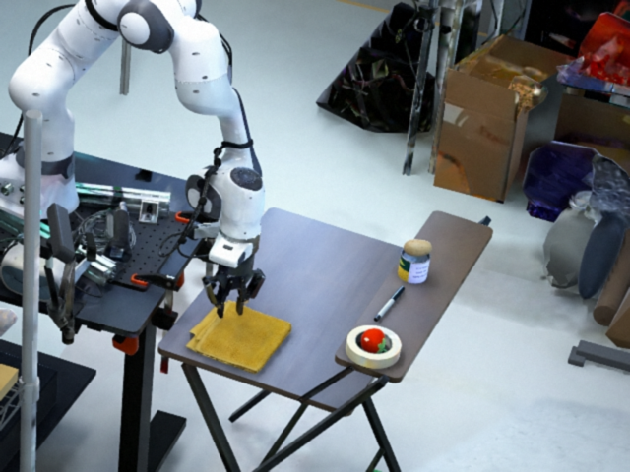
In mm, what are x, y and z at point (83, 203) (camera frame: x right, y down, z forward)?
(-524, -75, 4644)

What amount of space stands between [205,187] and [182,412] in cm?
121.0

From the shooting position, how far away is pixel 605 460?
17.463 ft

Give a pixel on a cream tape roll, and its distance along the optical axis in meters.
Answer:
[383, 363], 4.186 meters

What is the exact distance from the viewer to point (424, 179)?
6331 mm

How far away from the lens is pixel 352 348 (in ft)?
13.766

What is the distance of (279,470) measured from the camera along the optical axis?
16.944 feet

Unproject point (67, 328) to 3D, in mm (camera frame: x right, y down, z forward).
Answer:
(-521, 196, 4322)

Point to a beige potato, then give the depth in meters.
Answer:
(411,247), 4.419 meters

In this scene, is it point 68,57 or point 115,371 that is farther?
point 115,371

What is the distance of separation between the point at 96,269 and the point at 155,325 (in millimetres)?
188

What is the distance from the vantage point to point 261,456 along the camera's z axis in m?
5.201

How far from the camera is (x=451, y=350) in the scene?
222.00 inches

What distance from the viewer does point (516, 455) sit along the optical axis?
5.303m

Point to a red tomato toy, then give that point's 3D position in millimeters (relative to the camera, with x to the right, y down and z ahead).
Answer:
[374, 340], at (122, 214, 4198)

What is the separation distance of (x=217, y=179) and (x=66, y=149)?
39.6cm

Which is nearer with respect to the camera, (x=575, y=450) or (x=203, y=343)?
(x=203, y=343)

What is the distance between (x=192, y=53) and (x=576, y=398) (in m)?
1.851

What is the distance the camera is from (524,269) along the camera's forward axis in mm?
5988

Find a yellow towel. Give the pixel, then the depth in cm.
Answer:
(256, 343), 439.4 cm

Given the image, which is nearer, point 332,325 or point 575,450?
point 332,325
